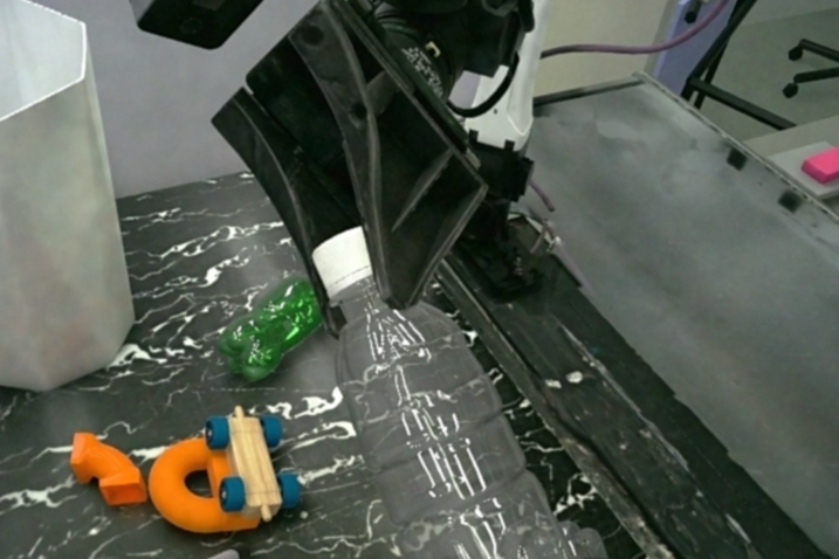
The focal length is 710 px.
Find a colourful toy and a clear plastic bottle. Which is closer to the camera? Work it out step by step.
Colourful toy: pixel (258, 491), depth ≈ 59.2 cm
Clear plastic bottle: pixel (404, 409), depth ≈ 26.1 cm
Compare the depths: 26.1 < 59.2
Closer: clear plastic bottle
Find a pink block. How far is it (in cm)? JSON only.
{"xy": [826, 167], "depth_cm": 104.2}
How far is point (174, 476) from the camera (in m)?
0.596
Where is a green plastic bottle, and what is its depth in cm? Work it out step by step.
Position in the image: (270, 329)
Endpoints: (254, 305), (290, 349)
Size in pixels = sqrt((290 - 254)^2 + (349 - 305)^2) = 57 px
True size ≈ 5.6 cm
Distance from the camera = focal length * true size / size in pixels = 710 * 5.6 / 57 = 69.8 cm
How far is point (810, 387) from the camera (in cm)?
78.6
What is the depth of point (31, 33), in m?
0.599
